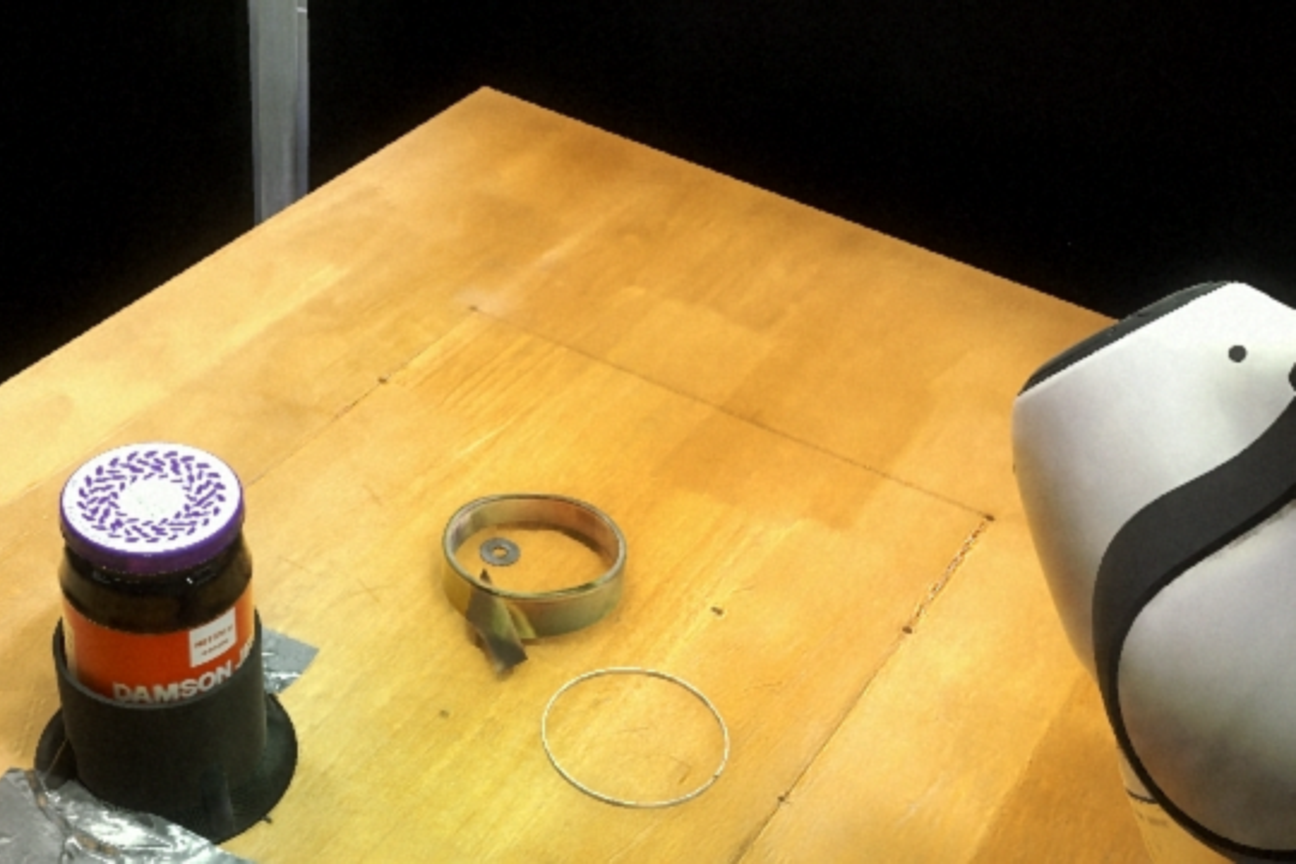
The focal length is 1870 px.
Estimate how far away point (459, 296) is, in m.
1.053
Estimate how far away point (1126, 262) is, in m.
1.197
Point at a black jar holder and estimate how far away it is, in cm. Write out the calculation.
Pixel: (226, 742)
Opposite edges: (41, 736), (292, 724)
Size in pixels = √((292 - 41)² + (736 - 724)²) = 251 px
Actual size ≈ 10.2 cm
Depth = focal length · actual size / size in pixels = 1870 · 10.2 / 251 = 76.0 cm
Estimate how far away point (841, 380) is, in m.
1.016
